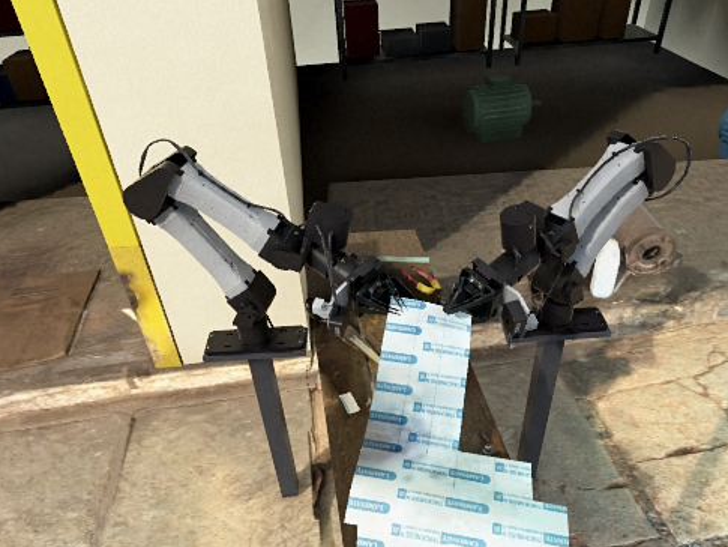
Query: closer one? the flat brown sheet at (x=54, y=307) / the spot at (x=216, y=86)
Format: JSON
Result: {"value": "spot at (x=216, y=86)"}
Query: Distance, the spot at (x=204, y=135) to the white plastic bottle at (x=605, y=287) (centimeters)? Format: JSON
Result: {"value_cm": 128}
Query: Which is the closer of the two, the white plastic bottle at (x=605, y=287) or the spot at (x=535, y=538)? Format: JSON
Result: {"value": "spot at (x=535, y=538)"}
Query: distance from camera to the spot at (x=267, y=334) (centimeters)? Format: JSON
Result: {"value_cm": 116}
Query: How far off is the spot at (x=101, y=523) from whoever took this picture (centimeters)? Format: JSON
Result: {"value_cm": 144}
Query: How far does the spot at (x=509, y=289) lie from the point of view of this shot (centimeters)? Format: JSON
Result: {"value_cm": 93}
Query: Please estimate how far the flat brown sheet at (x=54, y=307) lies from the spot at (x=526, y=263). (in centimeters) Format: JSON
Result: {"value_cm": 180}
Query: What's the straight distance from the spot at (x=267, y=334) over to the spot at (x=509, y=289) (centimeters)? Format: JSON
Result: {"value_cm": 50}
